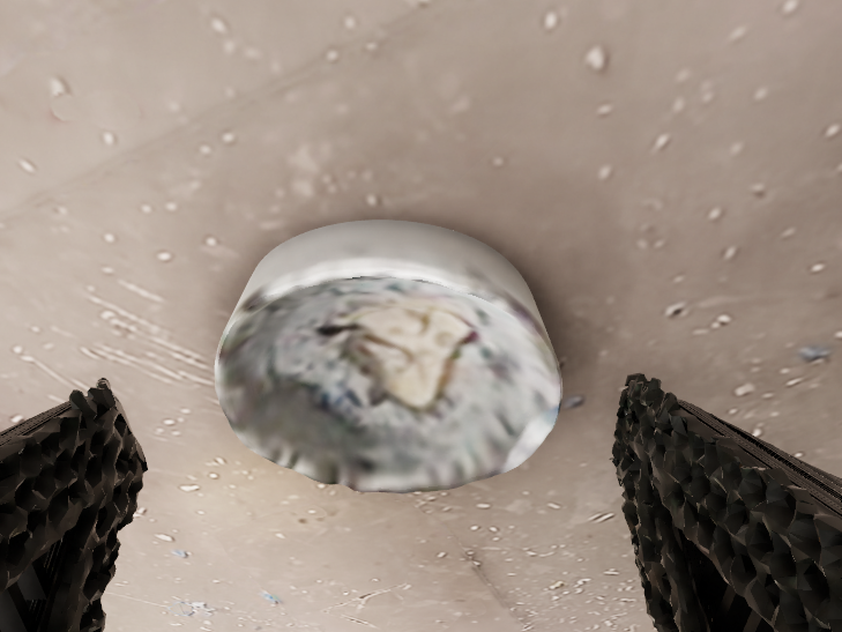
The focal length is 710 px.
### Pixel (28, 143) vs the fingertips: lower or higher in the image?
Higher

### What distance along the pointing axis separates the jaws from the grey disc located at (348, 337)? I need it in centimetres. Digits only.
1.3

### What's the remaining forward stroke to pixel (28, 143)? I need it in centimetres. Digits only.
0.8

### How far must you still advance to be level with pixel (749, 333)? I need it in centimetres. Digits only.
1.3

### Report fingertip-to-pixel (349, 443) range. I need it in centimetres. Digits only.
1.8

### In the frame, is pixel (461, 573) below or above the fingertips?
Below

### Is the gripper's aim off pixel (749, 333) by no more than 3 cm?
No

